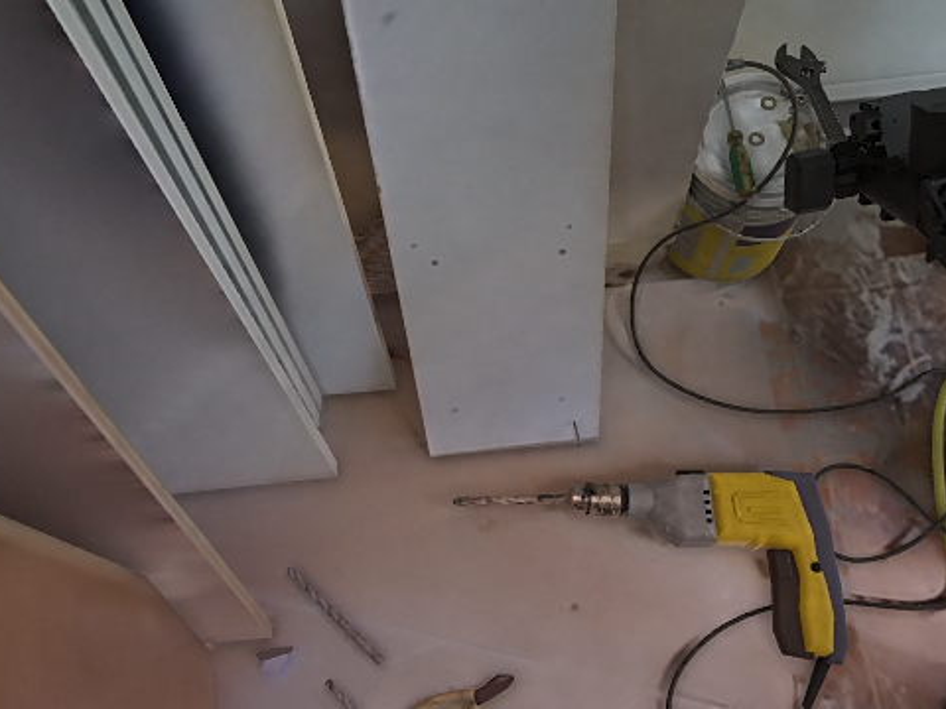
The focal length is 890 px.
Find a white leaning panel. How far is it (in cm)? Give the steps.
Location: (517, 270)
Edge pixels: (386, 228), (606, 228)
Size in the image = 606 - 386 = 220 px
Real size: about 21.6 cm
Depth = focal length * real size / size in the image = 890 * 21.6 / 220 = 87.4 cm
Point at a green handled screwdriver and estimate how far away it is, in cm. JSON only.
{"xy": [749, 188], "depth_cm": 100.0}
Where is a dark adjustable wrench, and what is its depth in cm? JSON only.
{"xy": [787, 64], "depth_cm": 101.6}
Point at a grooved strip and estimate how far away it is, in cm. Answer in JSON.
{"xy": [142, 56], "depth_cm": 62.0}
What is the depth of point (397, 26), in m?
0.709
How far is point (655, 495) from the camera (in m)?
1.058
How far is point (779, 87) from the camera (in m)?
1.082
